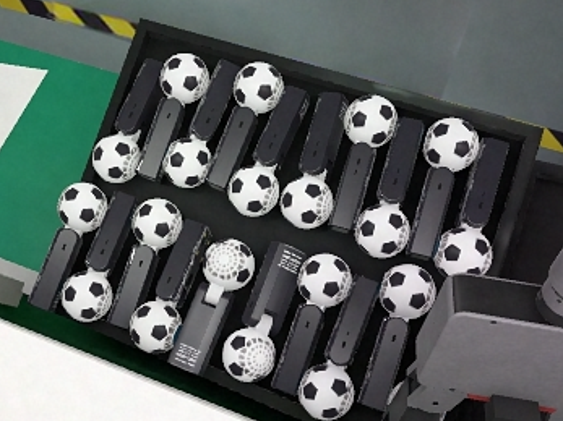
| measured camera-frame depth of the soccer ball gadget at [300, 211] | 92.6 cm |
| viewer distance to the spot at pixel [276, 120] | 97.2 cm |
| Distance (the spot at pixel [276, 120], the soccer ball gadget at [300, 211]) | 12.8 cm |
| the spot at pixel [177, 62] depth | 98.6 cm |
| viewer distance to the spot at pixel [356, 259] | 96.3 cm |
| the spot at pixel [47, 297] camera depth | 93.7 cm |
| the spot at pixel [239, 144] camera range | 97.1 cm |
